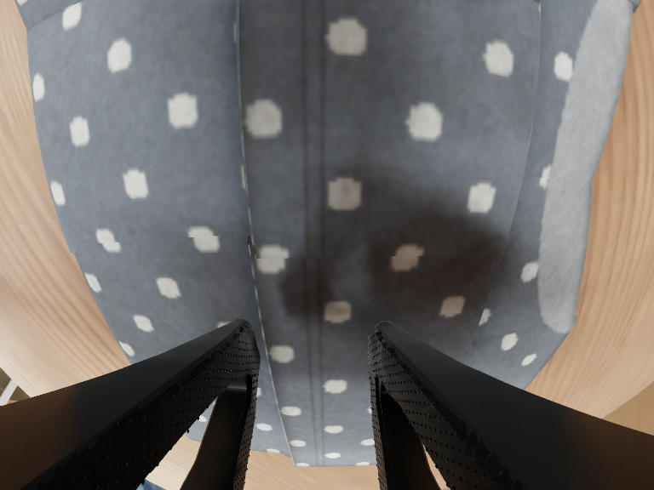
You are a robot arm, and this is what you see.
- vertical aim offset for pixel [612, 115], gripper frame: 68 millimeters up
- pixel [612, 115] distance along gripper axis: 15 millimeters
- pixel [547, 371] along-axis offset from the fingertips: 45 millimeters
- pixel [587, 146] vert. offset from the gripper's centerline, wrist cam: 55 millimeters up
